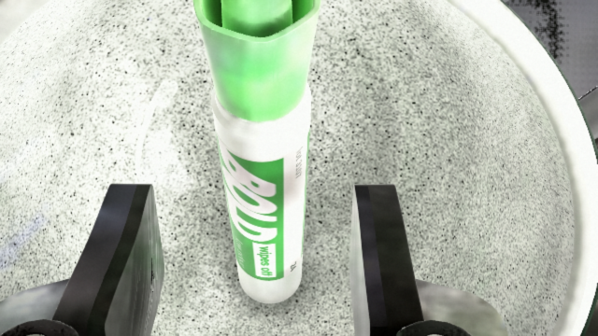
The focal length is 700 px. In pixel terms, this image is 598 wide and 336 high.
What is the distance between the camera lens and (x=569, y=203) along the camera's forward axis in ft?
0.398

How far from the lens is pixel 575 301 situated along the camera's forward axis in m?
0.125

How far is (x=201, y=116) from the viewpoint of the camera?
0.647 ft

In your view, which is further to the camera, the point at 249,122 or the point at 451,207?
the point at 451,207

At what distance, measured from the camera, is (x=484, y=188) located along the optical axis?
0.566ft

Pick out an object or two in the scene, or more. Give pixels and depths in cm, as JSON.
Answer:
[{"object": "green marker", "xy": [255, 148], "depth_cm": 12.3}]

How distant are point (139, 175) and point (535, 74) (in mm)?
122

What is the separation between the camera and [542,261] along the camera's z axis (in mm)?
137

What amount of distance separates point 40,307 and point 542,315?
0.090m

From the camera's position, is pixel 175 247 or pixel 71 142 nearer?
pixel 71 142

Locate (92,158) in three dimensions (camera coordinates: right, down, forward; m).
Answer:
(-0.055, -0.003, 0.188)

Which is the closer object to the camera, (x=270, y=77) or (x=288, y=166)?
(x=270, y=77)

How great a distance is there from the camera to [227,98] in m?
0.114

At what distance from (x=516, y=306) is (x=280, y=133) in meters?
0.064

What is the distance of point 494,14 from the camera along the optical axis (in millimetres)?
105

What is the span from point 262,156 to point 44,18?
44mm

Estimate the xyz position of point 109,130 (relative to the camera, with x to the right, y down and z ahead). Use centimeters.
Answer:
(-5.1, -1.0, 19.0)

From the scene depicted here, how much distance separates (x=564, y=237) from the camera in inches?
4.98
